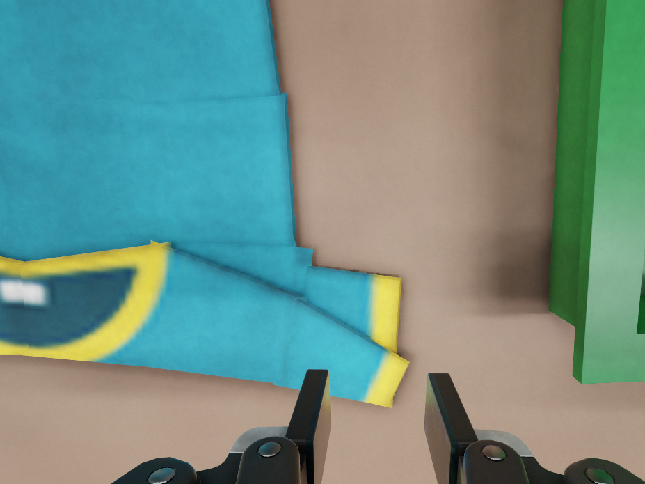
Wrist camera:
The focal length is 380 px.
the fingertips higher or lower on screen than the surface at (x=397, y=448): higher
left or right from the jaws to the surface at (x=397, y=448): right
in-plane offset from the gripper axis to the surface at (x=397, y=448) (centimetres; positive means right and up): (+2, -9)
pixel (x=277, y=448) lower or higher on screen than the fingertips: lower
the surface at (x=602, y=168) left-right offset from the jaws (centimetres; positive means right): +9
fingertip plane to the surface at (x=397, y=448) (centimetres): 10
